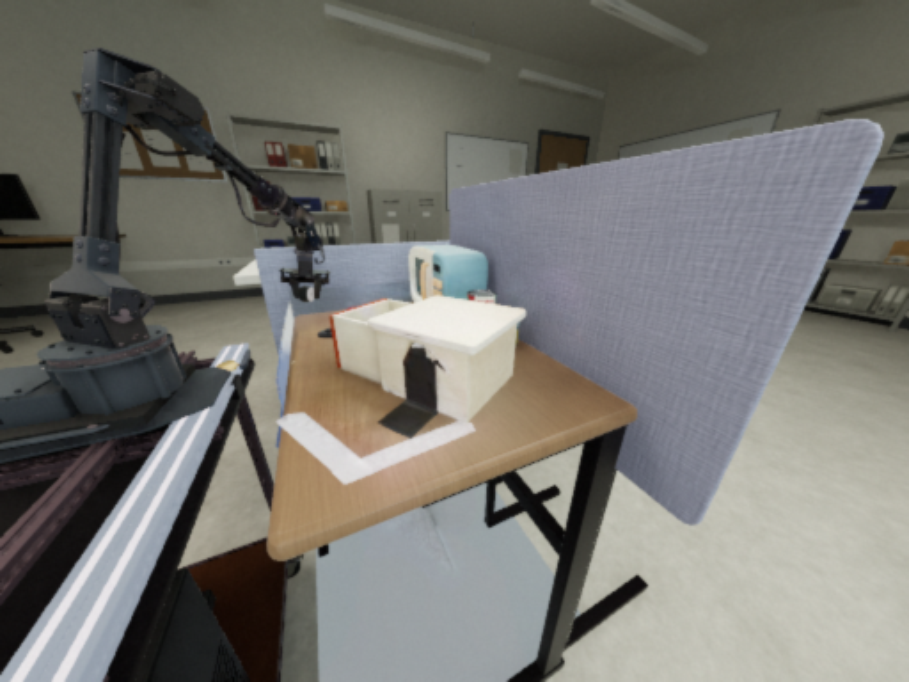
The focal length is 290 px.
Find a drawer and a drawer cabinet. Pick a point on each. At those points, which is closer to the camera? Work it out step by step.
Drawer: at (348, 345), depth: about 41.9 cm
Drawer cabinet: at (448, 375), depth: about 32.0 cm
Depths: 32.0 < 41.9
Answer: drawer cabinet
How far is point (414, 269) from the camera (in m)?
0.74
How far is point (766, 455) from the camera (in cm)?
117.8
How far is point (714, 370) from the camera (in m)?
0.29
